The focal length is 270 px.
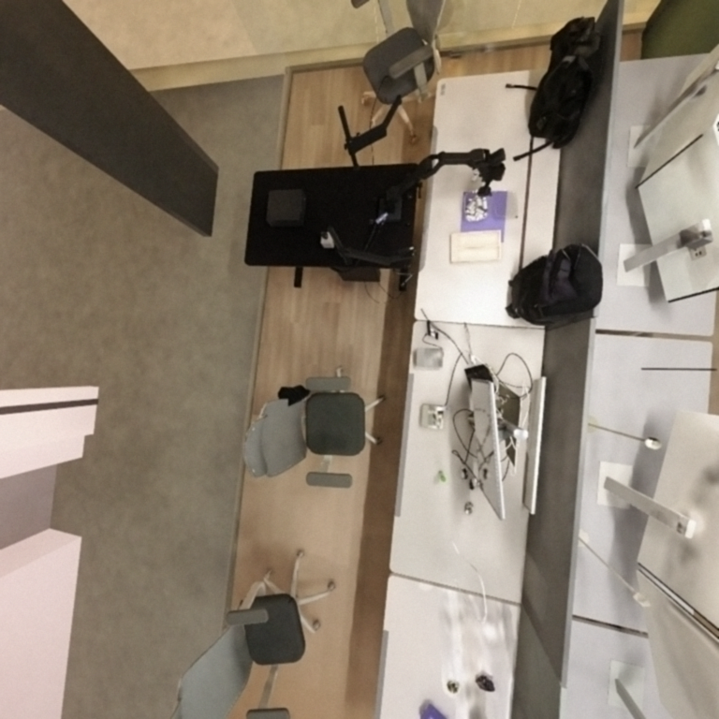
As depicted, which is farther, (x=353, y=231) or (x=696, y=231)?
(x=353, y=231)

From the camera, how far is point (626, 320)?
152.5 cm

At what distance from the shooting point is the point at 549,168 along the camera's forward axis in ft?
5.361

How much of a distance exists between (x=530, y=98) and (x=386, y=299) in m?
1.568

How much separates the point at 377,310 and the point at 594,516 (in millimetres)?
2024

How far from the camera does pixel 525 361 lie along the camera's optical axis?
5.288ft

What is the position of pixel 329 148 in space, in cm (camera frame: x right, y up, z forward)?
(-30.1, 209.1, 268.2)

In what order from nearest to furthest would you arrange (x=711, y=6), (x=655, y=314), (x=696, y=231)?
(x=696, y=231) → (x=655, y=314) → (x=711, y=6)

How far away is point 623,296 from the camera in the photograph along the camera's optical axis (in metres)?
1.532

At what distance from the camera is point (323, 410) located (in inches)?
83.24

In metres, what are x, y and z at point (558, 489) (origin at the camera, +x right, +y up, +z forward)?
(0.971, -0.633, 1.322)

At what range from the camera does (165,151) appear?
157.0cm

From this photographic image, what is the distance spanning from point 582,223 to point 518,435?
1.107 meters

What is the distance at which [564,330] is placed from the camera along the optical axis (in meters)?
1.410

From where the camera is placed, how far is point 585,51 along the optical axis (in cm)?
129.8

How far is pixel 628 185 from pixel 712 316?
0.850m

